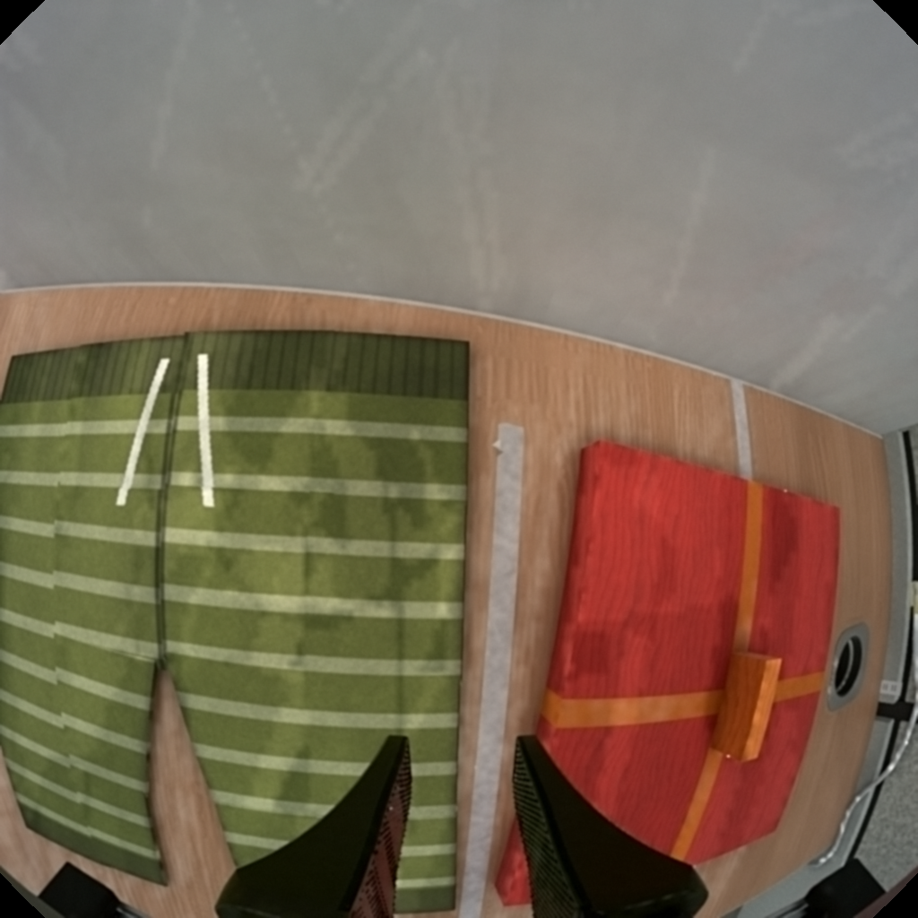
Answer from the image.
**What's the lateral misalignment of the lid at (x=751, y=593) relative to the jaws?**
right: 16.1 cm

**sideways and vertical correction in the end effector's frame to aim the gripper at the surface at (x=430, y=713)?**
left: 1.3 cm and down: 2.8 cm

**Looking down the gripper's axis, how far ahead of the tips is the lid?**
about 8.5 cm

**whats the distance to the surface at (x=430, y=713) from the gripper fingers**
about 6.5 cm

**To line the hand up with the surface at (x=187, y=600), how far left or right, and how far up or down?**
left: 12.0 cm and up: 2.2 cm

